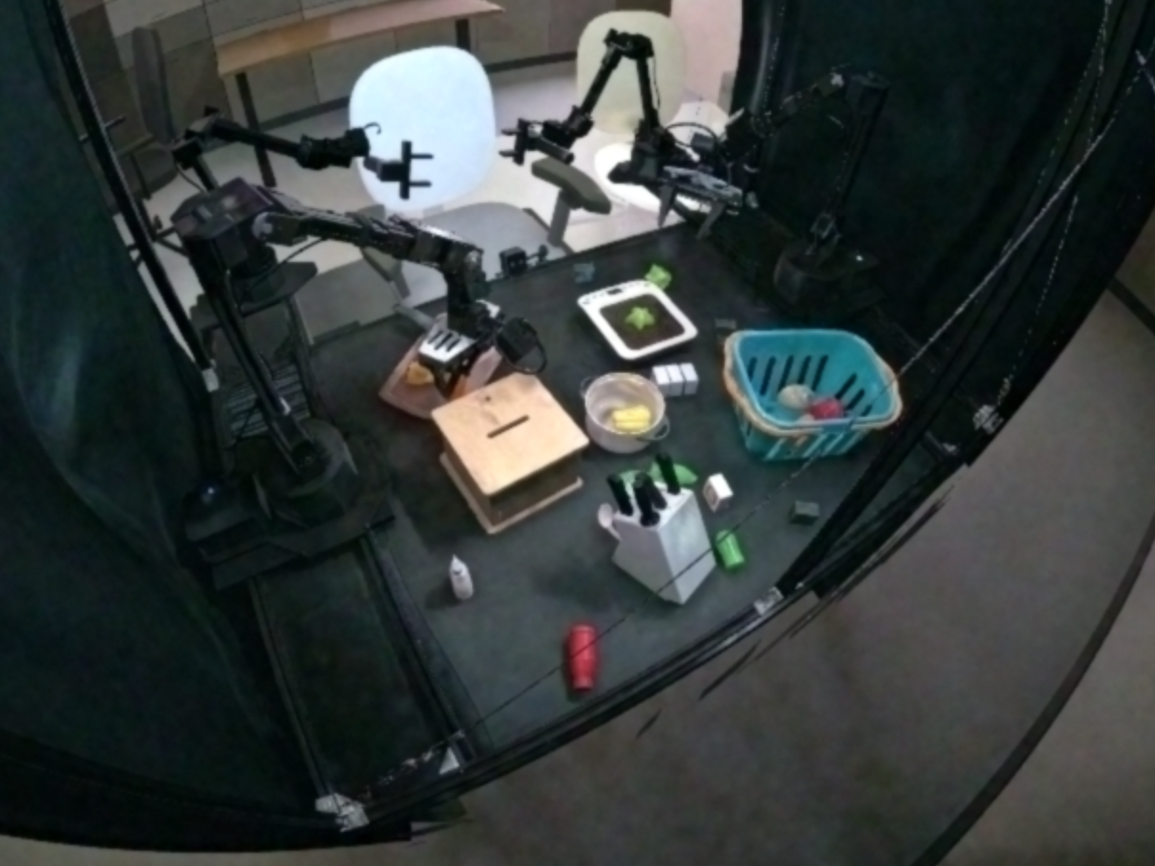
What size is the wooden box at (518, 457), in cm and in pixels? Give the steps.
Physical span ≈ 18.4 cm
Opposite edges: (480, 388), (546, 508)
Apparent span = √((546 − 480)² + (508 − 388)²) = 137 px
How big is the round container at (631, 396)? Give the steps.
Physical span ≈ 12.5 cm
Opposite edges: (617, 372), (632, 452)
Apparent span = √((632 − 617)² + (452 − 372)²) = 81 px
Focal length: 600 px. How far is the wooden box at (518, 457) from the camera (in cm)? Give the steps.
Depth = focal length × physical span ÷ apparent span = 600 × 18.4 ÷ 137 = 80.6 cm
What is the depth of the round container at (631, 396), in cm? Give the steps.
Depth = focal length × physical span ÷ apparent span = 600 × 12.5 ÷ 81 = 92.6 cm
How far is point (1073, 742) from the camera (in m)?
0.890
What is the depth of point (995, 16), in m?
0.576
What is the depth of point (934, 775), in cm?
113.6
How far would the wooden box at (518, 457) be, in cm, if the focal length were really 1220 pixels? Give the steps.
Depth = focal length × physical span ÷ apparent span = 1220 × 18.4 ÷ 137 = 163.9 cm
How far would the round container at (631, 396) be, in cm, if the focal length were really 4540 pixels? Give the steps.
Depth = focal length × physical span ÷ apparent span = 4540 × 12.5 ÷ 81 = 700.6 cm
